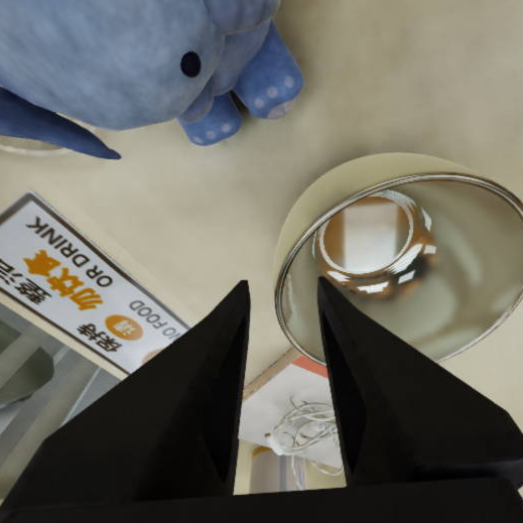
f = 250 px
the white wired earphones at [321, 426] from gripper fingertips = 0.202 m
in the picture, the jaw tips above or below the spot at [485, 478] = above
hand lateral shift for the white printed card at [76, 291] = 0.146 m left
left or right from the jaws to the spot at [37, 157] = left
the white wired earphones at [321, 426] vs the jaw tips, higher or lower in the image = lower
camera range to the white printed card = 0.179 m
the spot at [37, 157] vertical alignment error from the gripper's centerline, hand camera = 0.046 m up
